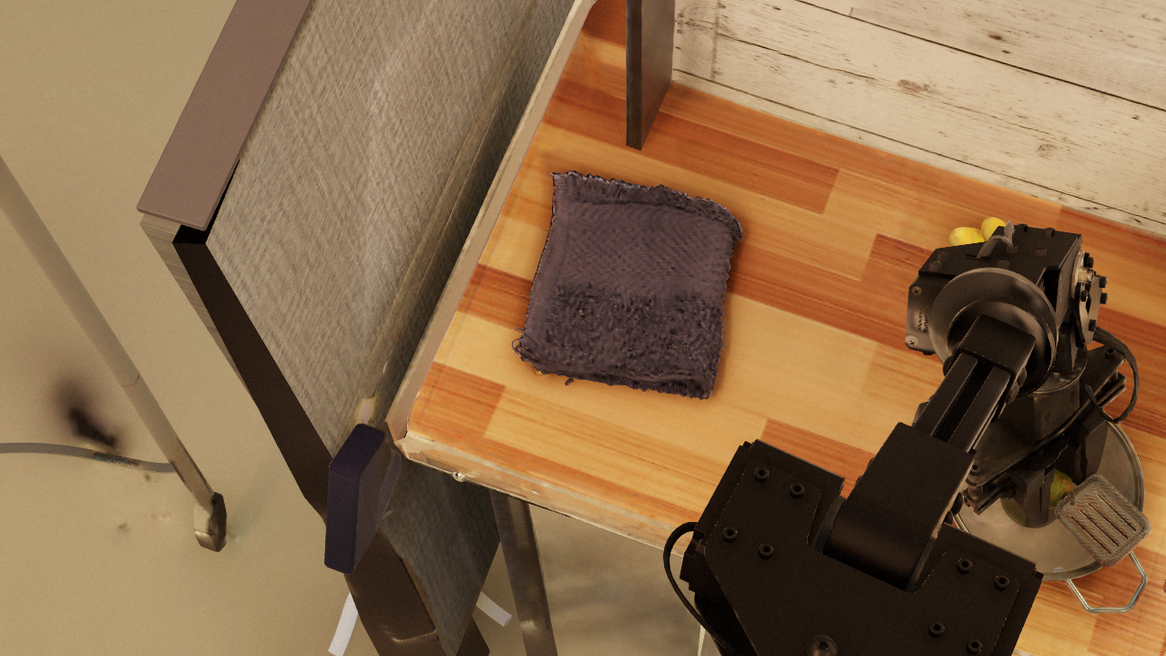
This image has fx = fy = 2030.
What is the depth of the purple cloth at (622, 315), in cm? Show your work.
Real size ≈ 11.2 cm
Edge pixels: (610, 386), (644, 185)
Size in the image = √((644 − 610)² + (386 − 185)²) = 204 px
Depth = focal length × real size ÷ size in the image = 2030 × 11.2 ÷ 204 = 111.5 cm
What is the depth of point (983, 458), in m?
0.922
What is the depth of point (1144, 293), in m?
1.057
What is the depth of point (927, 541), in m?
0.622
